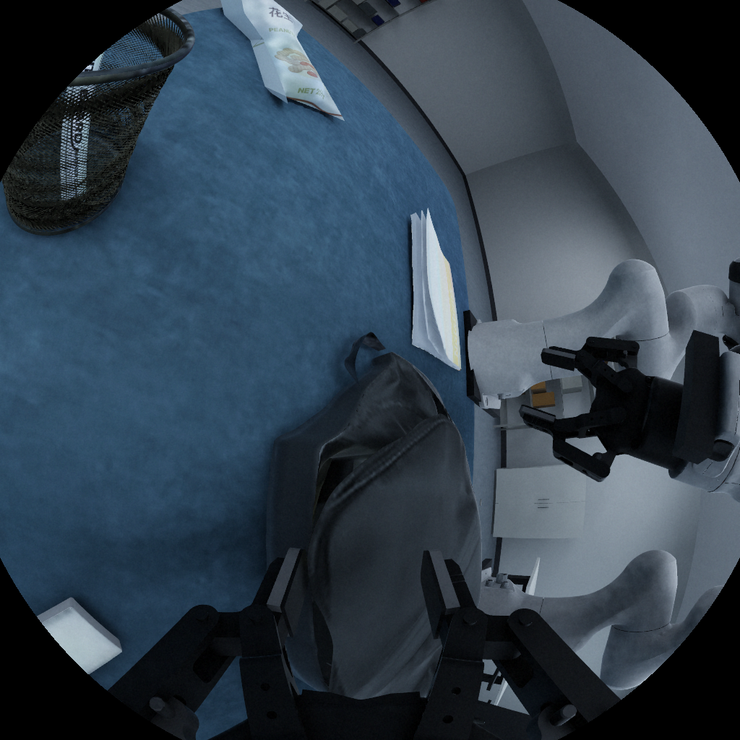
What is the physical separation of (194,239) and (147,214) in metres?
0.036

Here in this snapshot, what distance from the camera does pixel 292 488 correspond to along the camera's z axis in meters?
0.150

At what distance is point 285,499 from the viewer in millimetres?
150

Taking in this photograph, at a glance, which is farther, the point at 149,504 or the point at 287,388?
the point at 287,388

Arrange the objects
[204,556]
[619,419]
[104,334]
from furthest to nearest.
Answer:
[619,419], [204,556], [104,334]

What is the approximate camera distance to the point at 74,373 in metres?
0.083

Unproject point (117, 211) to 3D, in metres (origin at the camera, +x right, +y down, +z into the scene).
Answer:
(-0.143, -0.090, 0.098)

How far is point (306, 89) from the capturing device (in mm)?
209

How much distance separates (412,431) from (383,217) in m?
0.281

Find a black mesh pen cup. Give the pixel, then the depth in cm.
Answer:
(113,180), 7.8 cm

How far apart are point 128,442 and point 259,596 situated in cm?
9.4

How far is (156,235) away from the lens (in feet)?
0.396

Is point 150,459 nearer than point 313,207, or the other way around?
point 150,459

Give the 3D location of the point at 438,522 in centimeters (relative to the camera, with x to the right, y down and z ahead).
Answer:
(5.2, 11.5, 19.1)

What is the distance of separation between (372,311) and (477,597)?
0.377 meters

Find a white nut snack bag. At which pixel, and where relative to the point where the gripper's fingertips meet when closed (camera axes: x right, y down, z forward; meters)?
[276, 68], offset (-0.101, -0.422, 0.070)

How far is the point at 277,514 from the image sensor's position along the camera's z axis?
0.150m

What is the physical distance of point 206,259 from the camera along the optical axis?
0.485ft

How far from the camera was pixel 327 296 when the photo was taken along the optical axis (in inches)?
9.16
